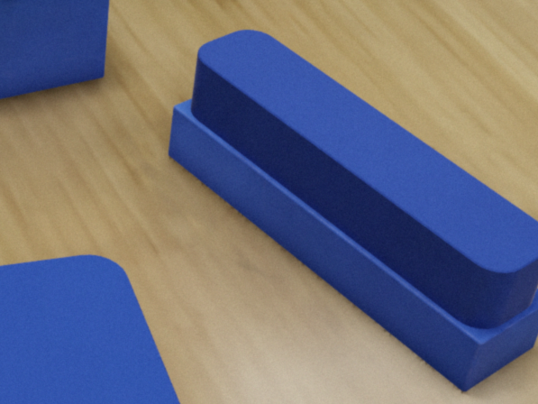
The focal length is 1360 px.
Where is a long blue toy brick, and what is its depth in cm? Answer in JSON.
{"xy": [319, 161], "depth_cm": 38.1}
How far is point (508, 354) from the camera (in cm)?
37.7
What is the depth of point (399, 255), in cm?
37.1
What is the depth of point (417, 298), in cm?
37.0
